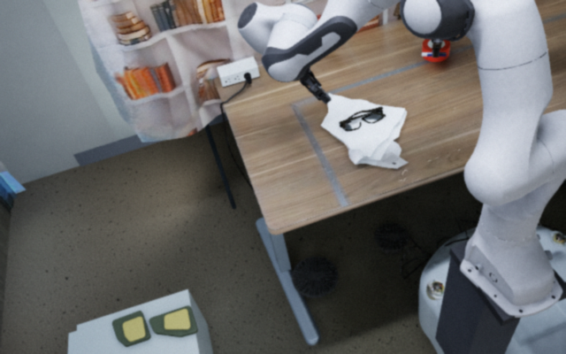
From this vantage point, how far off is the spot at (256, 41) in m? Just the number.

1.18

Identify whichever of the white power strip located at (231, 76) and the white cloth located at (370, 147) lies farther from the camera.

white power strip

what is distance of the black glasses located at (375, 114) to the camera
Report lengths in m. Just the number.

1.56

Could you tell me how far apart the white power strip located at (231, 76) and the black glasses located at (375, 114) really are in m? Just the number.

0.52

Report the point-to-point distance between the spot at (124, 189) and the dark round disc located at (317, 270). Report lengths in m. Just the number.

1.18

When you look at this photo, can you tell me which of the two, the spot at (227, 342) or the spot at (123, 88), is positioned farther away from the camera that took it?

spot at (227, 342)

